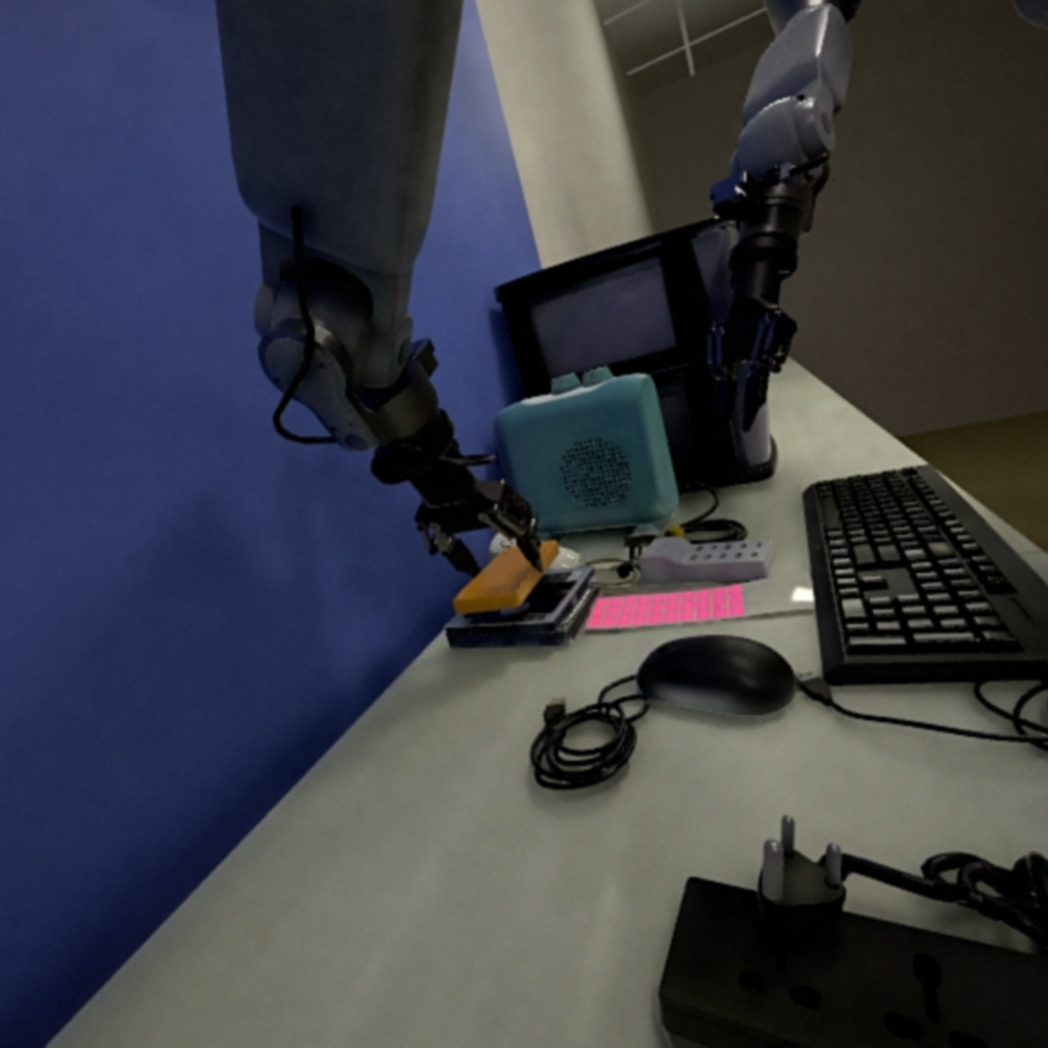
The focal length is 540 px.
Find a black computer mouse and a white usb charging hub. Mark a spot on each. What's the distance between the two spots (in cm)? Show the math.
Black computer mouse: at (759, 683), depth ≈ 36.0 cm
White usb charging hub: at (734, 557), depth ≈ 56.7 cm
Gap in the image plane ≈ 8.9 cm
Depth gap = 56.7 − 36.0 = 20.7 cm
Distance = √(gap in the image plane² + depth gap²) = √(8.9² + 20.7²) = 22.5 cm
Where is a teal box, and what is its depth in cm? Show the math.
Pixel: (550, 446)
Edges: (566, 375), (599, 529)
Apparent size = √((599 − 566)² + (529 − 375)²) = 157 px
Real size ≈ 22.4 cm
Depth = focal length × real size / apparent size = 540 × 22.4 / 157 = 77.0 cm
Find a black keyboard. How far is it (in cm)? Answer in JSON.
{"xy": [928, 606], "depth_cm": 39.9}
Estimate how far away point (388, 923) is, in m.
0.29
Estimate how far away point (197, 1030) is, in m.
0.26
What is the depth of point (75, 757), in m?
0.31
